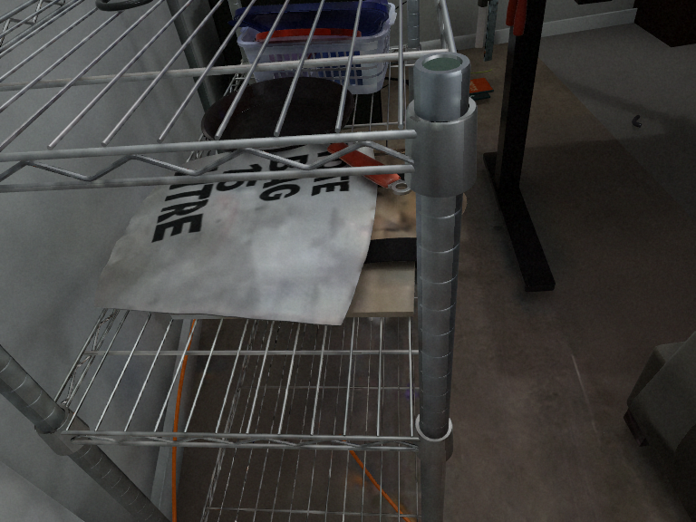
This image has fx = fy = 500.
Calculate the distance from point x=656, y=304 to point x=508, y=283. Answer in a sentence. -> In the real scene, point x=656, y=304 and point x=508, y=283 are separated by 0.39 meters, point to point.
Need to know how much deeper point x=656, y=304 is than point x=489, y=497. Answer in a sentence. -> The extra depth of point x=656, y=304 over point x=489, y=497 is 0.30 meters.
How far is point x=529, y=181 from me, looking through this camera? Answer in a sentence. -> Point x=529, y=181 is at a depth of 1.80 meters.
What is the Euclidean distance between point x=206, y=418 and point x=489, y=497? Answer in a sentence. -> The 3D distance between point x=206, y=418 and point x=489, y=497 comes to 0.70 meters.
